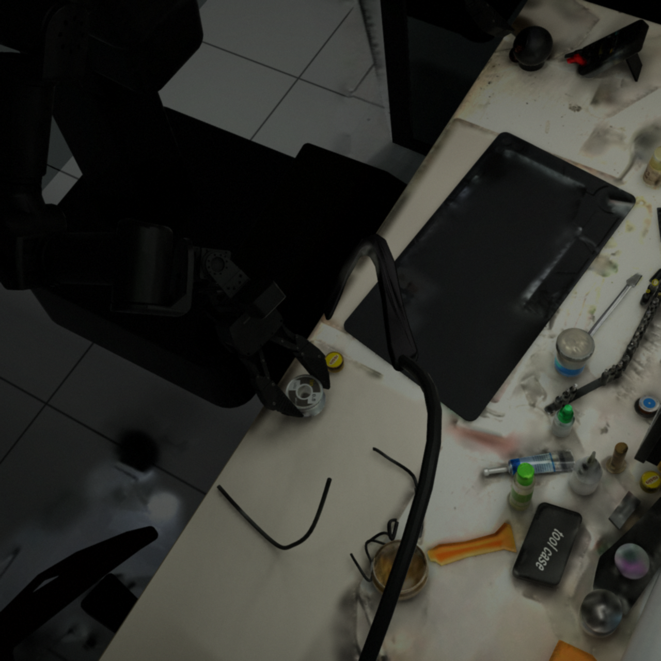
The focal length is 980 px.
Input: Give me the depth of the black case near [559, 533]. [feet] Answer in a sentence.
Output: In camera coordinates, the black case near [559, 533] has a depth of 4.4 feet.
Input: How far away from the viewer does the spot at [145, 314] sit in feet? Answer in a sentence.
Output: In this image, the depth of the spot at [145, 314] is roughly 7.1 feet.
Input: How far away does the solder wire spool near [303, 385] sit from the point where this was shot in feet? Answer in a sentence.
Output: Looking through the camera, the solder wire spool near [303, 385] is about 4.8 feet away.
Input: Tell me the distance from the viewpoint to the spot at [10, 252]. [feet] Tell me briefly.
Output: The scene depth at the spot at [10, 252] is 4.6 feet.
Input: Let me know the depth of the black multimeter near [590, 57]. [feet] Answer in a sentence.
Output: The black multimeter near [590, 57] lies at roughly 5.7 feet from the camera.
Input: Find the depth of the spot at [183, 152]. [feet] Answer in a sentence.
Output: From the lens, the spot at [183, 152] is about 7.9 feet away.
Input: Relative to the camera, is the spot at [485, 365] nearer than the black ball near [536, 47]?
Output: yes
